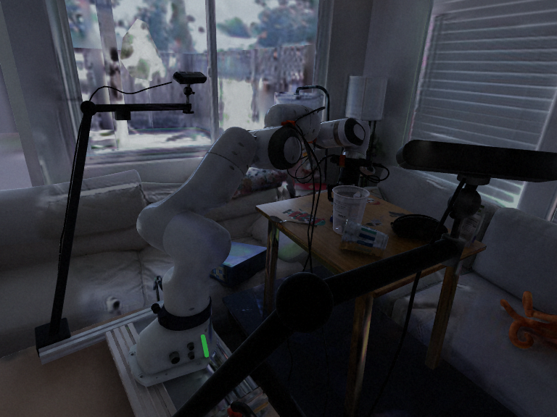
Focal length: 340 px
| farther one between the shelf lamp located at column 369, row 100 and the black case located at column 413, row 229 | shelf lamp |
| estimated depth of the cup located at column 357, row 236 (inches) | 37 |
| farther target (the point at column 471, row 181, the point at column 298, row 342) | point at column 298, row 342 |
| the black case located at column 413, row 229 to the shelf lamp located at column 369, row 100 dist (inches) | 73 |
| 3D dist the cup located at column 357, row 236 to the point at column 433, row 398 (inches) | 27 |
